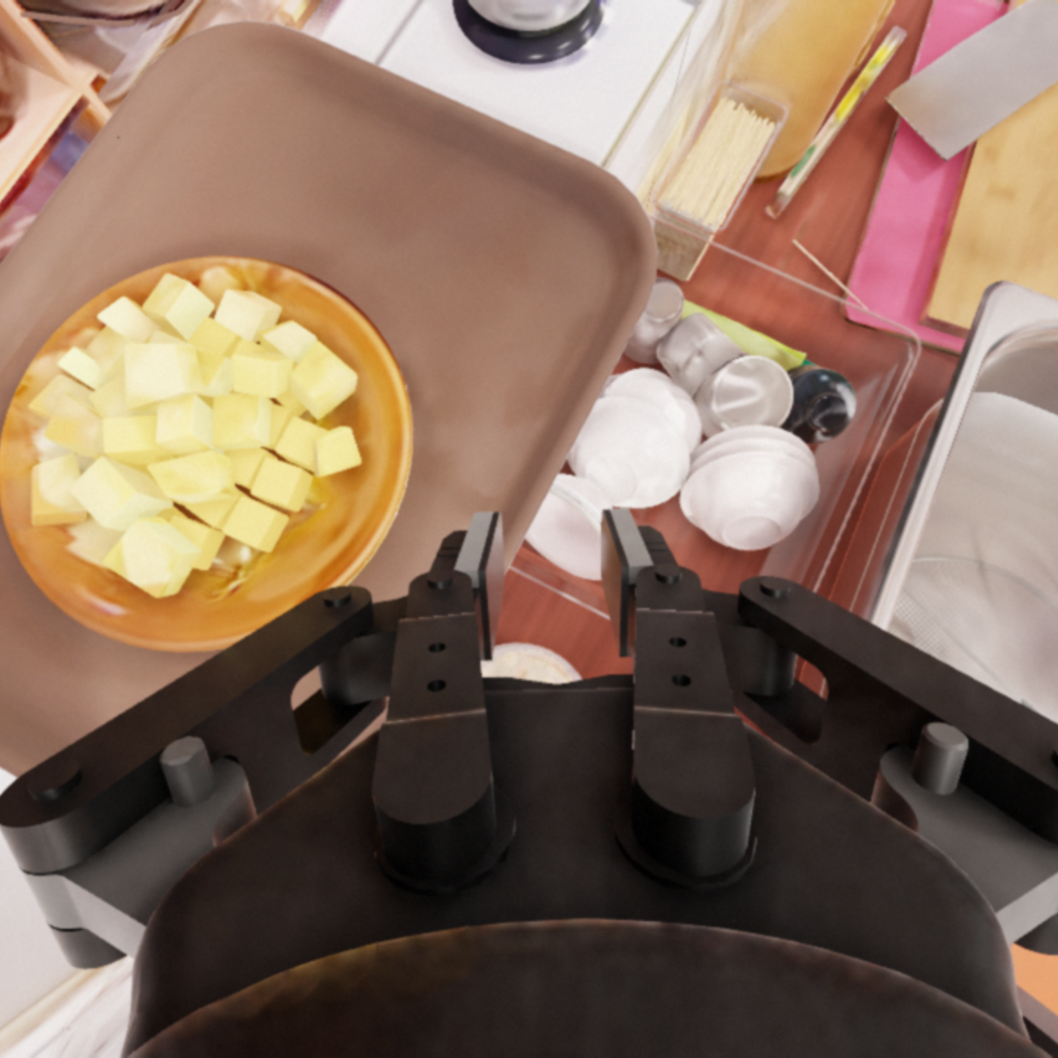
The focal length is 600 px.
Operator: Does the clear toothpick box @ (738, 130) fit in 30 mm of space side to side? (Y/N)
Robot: N
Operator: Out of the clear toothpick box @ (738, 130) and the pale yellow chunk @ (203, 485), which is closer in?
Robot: The pale yellow chunk
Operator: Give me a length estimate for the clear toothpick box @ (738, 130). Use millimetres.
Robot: About 118 mm
